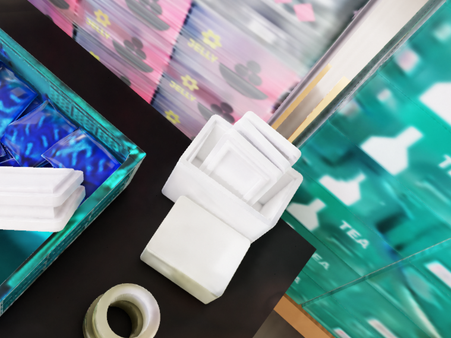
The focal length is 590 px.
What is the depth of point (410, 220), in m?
1.335
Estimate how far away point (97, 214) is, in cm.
120.3
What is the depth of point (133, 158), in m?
1.101
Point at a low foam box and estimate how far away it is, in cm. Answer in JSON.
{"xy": [220, 250], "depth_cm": 116.1}
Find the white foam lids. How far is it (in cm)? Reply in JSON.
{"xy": [37, 179], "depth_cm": 105.5}
